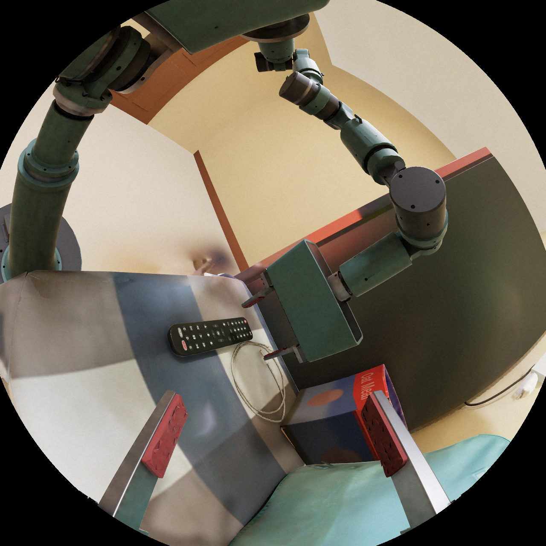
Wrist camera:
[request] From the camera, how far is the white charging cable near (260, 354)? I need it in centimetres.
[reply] 43.4 cm
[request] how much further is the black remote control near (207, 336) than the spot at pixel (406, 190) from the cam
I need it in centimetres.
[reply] 17.6 cm
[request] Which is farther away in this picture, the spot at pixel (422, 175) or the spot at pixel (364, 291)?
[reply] the spot at pixel (364, 291)
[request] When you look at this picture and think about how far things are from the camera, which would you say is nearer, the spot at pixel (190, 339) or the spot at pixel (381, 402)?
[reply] the spot at pixel (381, 402)
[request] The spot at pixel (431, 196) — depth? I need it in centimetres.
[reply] 11.9 cm
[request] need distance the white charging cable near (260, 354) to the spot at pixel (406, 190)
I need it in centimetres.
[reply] 42.0 cm
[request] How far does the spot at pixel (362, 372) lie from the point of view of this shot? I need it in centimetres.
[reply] 42.8 cm
